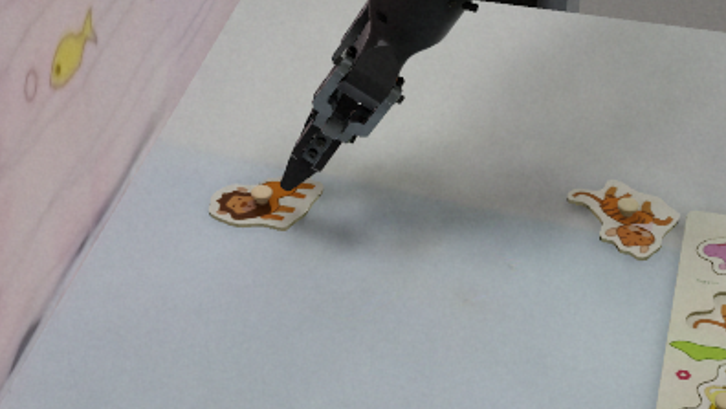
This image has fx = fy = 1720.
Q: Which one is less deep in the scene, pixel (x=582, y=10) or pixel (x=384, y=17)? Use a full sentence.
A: Out of pixel (x=582, y=10) and pixel (x=384, y=17), closest to the camera is pixel (x=384, y=17).
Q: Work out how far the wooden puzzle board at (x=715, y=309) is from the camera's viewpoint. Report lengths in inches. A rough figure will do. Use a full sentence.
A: The z-distance from the camera to the wooden puzzle board at (x=715, y=309) is 38 inches.
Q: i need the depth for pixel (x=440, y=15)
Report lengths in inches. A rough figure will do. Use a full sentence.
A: Seen from the camera, pixel (x=440, y=15) lies at a depth of 36 inches.
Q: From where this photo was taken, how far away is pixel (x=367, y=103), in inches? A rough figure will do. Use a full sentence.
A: In this image, the depth of pixel (x=367, y=103) is roughly 37 inches.
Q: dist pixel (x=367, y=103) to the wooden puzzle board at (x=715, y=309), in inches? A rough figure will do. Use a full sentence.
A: The straight-line distance between pixel (x=367, y=103) and the wooden puzzle board at (x=715, y=309) is 9 inches.
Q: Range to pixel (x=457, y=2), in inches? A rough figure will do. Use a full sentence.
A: The camera is separated from pixel (x=457, y=2) by 35 inches.
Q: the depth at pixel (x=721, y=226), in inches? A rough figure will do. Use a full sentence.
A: From the lens, pixel (x=721, y=226) is about 40 inches away.
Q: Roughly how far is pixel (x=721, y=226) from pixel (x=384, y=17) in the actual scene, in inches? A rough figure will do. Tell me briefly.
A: Straight-line distance, pixel (x=721, y=226) to pixel (x=384, y=17): 10 inches.
